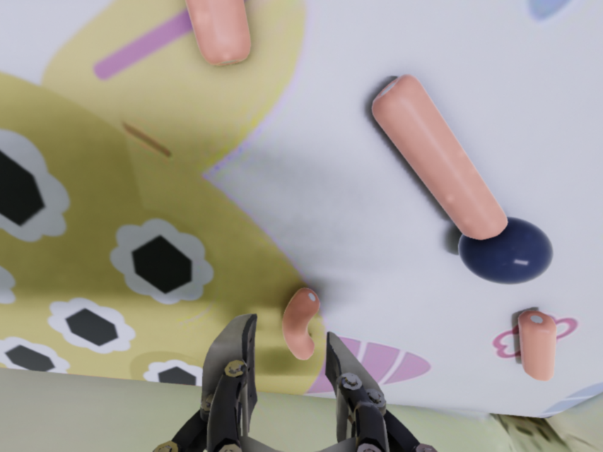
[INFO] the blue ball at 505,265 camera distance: 11.3 cm
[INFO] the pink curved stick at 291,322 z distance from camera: 15.2 cm
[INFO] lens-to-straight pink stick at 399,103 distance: 8.5 cm
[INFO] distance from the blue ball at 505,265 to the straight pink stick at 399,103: 9.1 cm
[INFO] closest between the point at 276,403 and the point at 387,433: The point at 387,433
